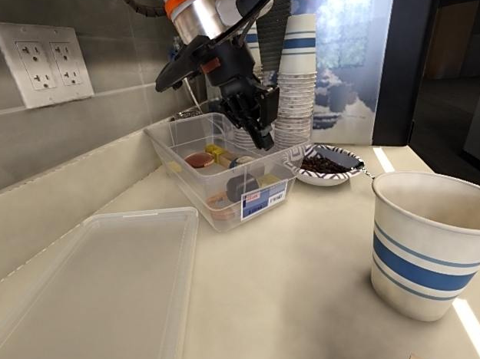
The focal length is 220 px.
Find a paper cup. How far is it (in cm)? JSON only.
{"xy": [420, 256], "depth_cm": 17.3}
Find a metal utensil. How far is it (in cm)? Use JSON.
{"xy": [336, 156], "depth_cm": 43.1}
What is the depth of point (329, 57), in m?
0.529
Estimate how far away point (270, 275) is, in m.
0.259
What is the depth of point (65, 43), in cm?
36.1
